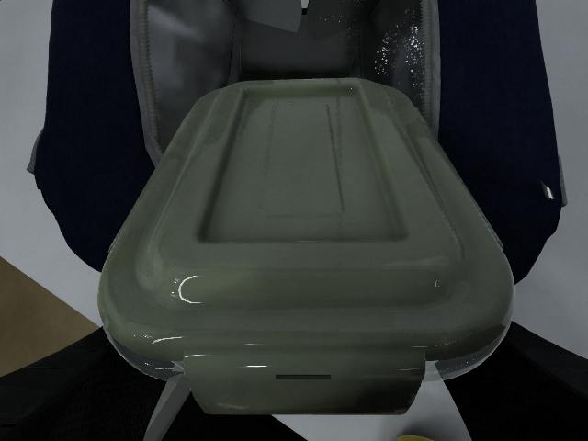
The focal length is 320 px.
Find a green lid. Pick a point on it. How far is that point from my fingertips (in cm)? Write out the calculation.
Where the fingertips would meet: pixel (302, 305), depth ~ 11.9 cm
Green lid: pixel (244, 243), depth ~ 7.5 cm
Ahead = object depth - fingertip depth = 7.5 - 11.9 = -4.4 cm
Right of the fingertips ~ -1.4 cm
Down from the fingertips ~ -2.6 cm
Distance = sqrt(ahead**2 + right**2 + down**2) = sqrt((-4.4)**2 + (-1.4)**2 + (-2.6)**2) = 5.3 cm
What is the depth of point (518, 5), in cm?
14.8
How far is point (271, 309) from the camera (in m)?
0.068
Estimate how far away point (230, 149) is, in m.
0.111
